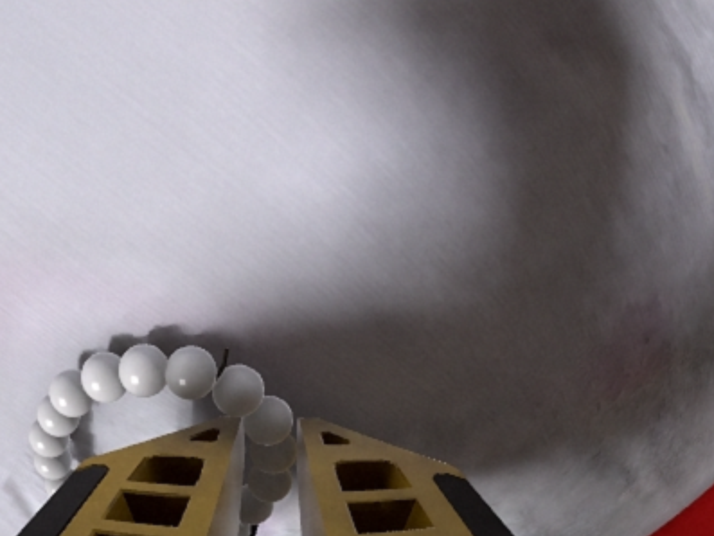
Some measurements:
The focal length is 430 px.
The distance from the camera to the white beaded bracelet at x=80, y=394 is 70 mm.
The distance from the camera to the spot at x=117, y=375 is 71 mm.
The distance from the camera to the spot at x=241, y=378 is 75 mm.
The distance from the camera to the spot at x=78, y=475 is 52 mm.
